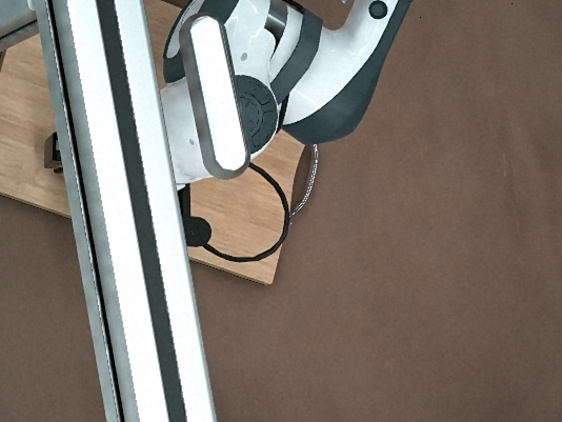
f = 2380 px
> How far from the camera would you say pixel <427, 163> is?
Around 2.5 m.
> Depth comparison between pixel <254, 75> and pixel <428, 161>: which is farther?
Pixel <428, 161>.
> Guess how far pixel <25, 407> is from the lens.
Around 2.3 m.
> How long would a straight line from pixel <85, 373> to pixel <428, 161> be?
Around 0.4 m.
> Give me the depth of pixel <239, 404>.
Around 2.4 m.
